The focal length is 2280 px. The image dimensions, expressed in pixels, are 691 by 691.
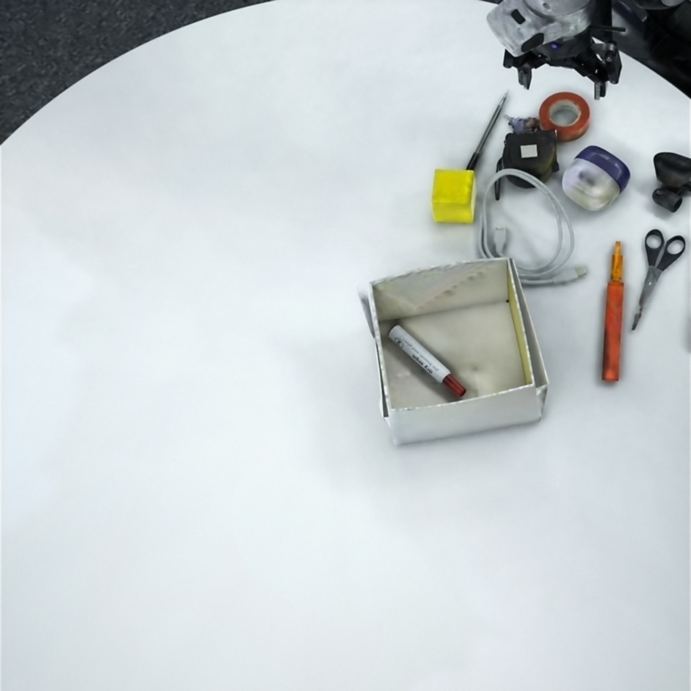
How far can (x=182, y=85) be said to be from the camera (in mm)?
3052

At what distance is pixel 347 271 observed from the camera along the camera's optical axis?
9.477 ft

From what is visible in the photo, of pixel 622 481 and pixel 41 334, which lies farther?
pixel 41 334

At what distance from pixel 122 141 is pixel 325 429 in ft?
1.697

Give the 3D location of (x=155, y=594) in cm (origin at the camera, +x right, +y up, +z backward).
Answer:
(-22.6, -29.6, -271.0)

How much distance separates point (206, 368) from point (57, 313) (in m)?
0.215

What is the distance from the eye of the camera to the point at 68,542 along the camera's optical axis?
2.754 metres

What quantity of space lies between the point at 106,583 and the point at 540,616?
519mm

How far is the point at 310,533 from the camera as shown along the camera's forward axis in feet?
8.938

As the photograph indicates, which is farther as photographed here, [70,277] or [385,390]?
[70,277]

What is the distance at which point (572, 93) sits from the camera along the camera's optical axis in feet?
9.691

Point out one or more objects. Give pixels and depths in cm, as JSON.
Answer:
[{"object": "red tape roll", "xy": [551, 103], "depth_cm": 295.0}, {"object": "scissors", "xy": [665, 258], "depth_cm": 284.0}, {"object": "coiled white cable", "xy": [520, 175], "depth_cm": 287.0}]

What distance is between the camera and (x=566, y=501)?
8.883 feet

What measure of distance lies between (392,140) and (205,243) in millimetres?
281

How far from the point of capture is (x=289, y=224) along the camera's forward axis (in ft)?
9.615

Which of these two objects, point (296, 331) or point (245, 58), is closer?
point (296, 331)

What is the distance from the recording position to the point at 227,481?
276.9 centimetres

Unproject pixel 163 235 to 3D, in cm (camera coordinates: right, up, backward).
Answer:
(-23.5, 14.2, -294.4)
